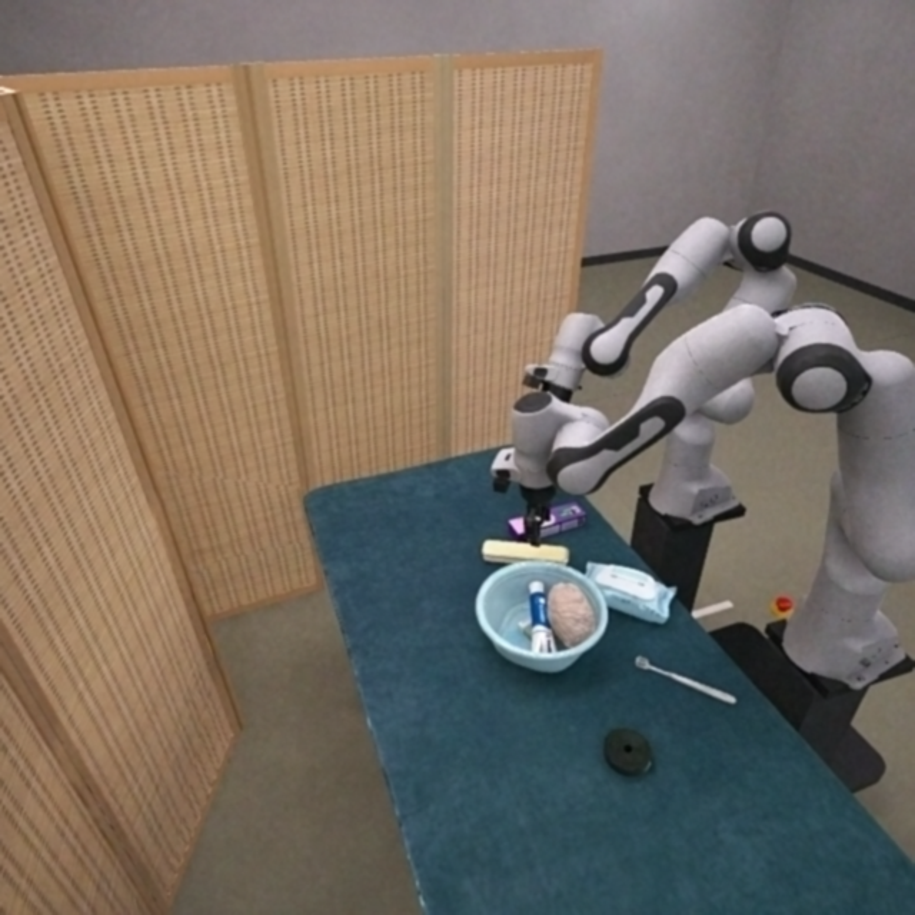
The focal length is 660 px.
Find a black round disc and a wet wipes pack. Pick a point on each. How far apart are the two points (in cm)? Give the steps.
Black round disc: pixel (625, 757), depth ~ 111.0 cm
Wet wipes pack: pixel (624, 592), depth ~ 138.0 cm
Difference across the image ~ 23.1 cm
Depth difference = 138.0 - 111.0 = 27.0 cm
Distance = sqrt(difference across the image**2 + depth difference**2) = sqrt(23.1**2 + 27.0**2) = 35.5 cm
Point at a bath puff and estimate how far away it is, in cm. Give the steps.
Position in the image: (565, 622)
Opposite edges: (550, 625), (588, 602)
Size in the image = sqrt((588 - 550)**2 + (625 - 602)**2) = 44 px
Actual size ~ 8.8 cm
Depth = focal length * actual size / size in the image = 660 * 8.8 / 44 = 132.0 cm
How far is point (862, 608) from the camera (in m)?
1.148
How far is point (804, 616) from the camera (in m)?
1.244
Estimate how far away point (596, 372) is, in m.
1.434
